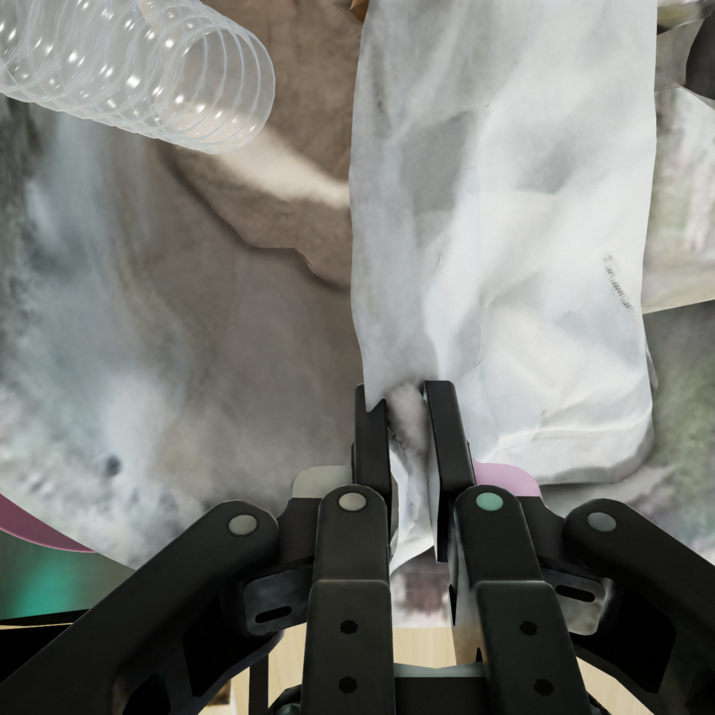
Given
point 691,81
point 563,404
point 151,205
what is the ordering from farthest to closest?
point 691,81, point 151,205, point 563,404

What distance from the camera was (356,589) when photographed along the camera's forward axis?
10.8 centimetres

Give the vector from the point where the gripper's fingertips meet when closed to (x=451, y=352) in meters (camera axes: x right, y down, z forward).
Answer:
(0.012, -0.015, 0.003)

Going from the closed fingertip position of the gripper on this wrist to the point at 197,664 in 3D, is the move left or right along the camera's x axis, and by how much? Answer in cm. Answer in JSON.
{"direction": "left", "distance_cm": 3.9}

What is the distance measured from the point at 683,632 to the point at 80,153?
177mm

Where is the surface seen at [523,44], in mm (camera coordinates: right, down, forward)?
(33, -63, 147)

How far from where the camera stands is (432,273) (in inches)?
6.57

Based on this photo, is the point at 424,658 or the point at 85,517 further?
the point at 424,658

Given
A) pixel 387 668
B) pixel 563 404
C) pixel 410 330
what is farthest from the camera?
pixel 563 404

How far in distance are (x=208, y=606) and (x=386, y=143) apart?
0.10 metres

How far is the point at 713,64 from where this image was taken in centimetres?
24.7

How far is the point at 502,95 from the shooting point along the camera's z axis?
0.498ft

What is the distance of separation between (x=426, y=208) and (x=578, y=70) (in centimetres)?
4.4

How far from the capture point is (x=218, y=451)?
7.64 inches

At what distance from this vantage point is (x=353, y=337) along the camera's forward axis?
0.846 ft

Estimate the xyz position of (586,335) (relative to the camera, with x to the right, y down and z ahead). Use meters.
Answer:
(0.059, -0.006, 0.190)

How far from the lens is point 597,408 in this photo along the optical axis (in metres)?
0.20

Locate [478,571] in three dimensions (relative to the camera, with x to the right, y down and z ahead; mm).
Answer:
(19, 34, 115)

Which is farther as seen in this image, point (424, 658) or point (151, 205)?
point (424, 658)

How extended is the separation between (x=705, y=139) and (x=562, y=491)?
101 millimetres

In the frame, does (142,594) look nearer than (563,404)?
Yes

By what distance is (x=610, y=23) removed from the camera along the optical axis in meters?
0.15

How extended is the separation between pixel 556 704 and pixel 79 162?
0.17m

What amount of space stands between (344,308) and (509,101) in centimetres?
12.7

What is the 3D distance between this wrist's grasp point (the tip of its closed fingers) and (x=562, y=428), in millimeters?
54

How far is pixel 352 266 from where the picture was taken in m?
0.15

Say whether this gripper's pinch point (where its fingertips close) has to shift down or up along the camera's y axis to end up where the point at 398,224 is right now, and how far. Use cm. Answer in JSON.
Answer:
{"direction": "up", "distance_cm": 4.2}
